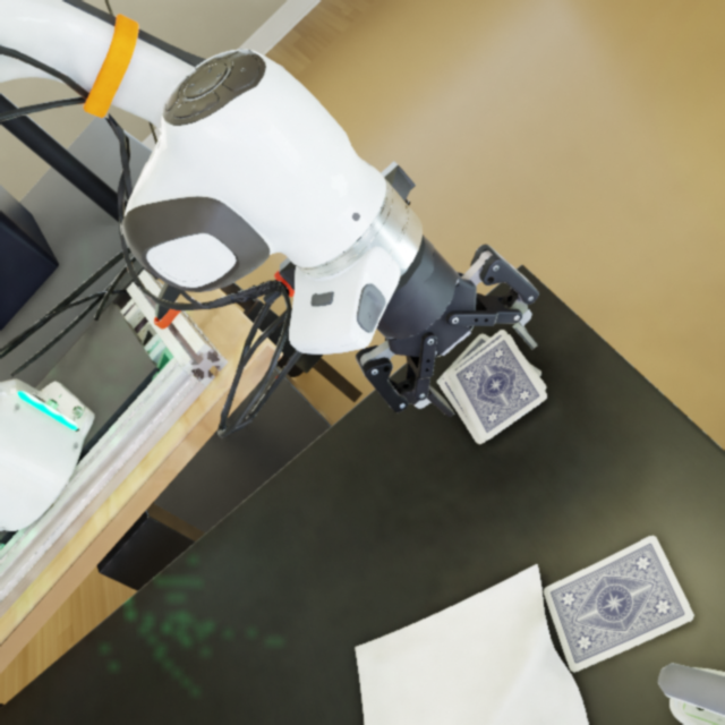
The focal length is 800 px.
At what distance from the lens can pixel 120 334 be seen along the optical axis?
1017 mm

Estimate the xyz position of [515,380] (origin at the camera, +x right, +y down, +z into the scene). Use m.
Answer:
(0.130, 0.015, 0.677)

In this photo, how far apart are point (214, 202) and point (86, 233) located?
0.932 m

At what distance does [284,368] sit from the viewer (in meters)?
0.625

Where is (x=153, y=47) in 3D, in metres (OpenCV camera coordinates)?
(-0.152, -0.230, 0.581)

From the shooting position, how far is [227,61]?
48.7 cm

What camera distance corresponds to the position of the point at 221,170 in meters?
0.488

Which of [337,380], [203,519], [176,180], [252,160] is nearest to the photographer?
[252,160]

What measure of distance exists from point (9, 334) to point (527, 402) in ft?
3.190

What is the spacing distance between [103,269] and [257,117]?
70.9 cm

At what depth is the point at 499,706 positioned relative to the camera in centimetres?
52.9

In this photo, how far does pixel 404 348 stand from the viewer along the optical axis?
2.079 feet

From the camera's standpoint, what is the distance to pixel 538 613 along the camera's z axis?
0.543m

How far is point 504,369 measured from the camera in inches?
27.22

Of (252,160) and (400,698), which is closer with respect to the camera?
(252,160)

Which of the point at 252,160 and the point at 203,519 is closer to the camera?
the point at 252,160

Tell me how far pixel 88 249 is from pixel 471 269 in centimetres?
87.1

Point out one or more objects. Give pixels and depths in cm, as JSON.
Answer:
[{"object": "single playing card", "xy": [628, 619], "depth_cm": 52.0}]
